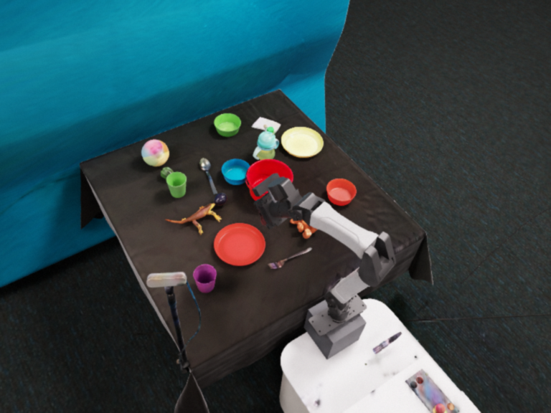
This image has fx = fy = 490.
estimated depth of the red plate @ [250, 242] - 1.81 m
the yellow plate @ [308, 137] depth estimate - 2.17 m
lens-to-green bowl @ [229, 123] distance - 2.20 m
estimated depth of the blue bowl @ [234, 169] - 2.03 m
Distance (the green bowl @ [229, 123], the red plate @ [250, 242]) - 0.65 m
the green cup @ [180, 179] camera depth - 1.92 m
